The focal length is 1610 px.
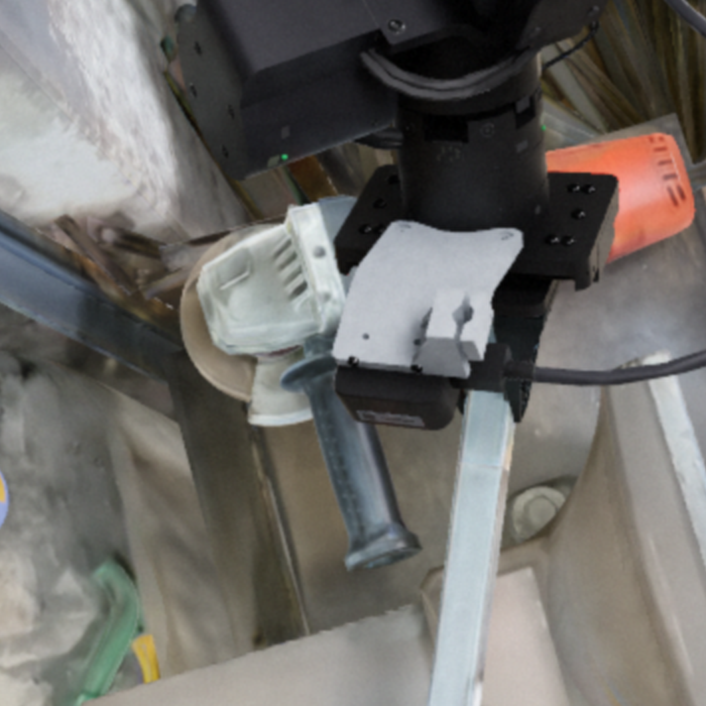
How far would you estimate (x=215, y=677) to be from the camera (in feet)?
2.637

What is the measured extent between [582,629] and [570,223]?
7.94 inches

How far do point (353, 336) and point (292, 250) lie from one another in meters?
0.260

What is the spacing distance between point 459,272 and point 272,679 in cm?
29.2

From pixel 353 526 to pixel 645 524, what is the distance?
0.177 meters

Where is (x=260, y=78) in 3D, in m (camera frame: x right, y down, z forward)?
(-0.030, -0.088, 0.530)

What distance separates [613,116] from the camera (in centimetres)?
153.7

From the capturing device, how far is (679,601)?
0.684m

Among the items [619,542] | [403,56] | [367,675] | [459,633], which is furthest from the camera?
[367,675]

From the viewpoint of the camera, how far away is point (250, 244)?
857 millimetres

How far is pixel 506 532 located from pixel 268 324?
6.78 inches

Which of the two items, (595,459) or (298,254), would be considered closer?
(595,459)

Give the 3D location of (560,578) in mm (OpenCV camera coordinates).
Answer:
(96, 104, 745)

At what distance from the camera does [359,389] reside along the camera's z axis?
587 millimetres

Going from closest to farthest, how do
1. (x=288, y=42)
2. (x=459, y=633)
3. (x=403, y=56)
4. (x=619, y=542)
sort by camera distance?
(x=288, y=42)
(x=403, y=56)
(x=459, y=633)
(x=619, y=542)

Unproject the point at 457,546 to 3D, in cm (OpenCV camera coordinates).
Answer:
(4.4, 8.1, 67.5)

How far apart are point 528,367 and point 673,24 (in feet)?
3.083

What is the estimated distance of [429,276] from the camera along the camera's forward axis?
23.39 inches

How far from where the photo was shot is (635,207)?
2.756 ft

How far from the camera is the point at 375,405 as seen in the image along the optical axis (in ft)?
1.928

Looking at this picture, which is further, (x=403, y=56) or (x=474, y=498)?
(x=474, y=498)

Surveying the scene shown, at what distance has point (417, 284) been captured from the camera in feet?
1.948

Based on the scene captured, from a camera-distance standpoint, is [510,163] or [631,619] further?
[631,619]
